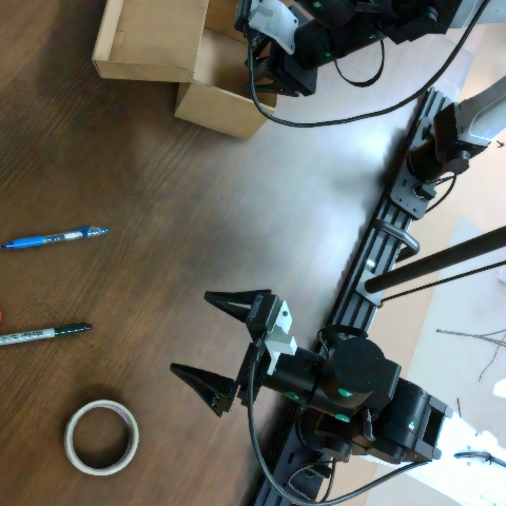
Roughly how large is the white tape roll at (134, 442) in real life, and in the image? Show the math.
Actual span ≈ 8.9 cm
Edges: (101, 400), (101, 475)
Span in the image = 475 − 400 = 75 px
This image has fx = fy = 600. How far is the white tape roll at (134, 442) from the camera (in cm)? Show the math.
Distance = focal length × actual span / span in the image = 600 × 8.9 / 75 = 71.2 cm
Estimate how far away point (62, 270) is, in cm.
81.9
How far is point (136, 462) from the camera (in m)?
0.780
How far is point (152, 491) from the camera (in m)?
0.776
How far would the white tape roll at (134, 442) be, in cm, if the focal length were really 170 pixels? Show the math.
Distance = focal length × actual span / span in the image = 170 × 8.9 / 75 = 20.2 cm
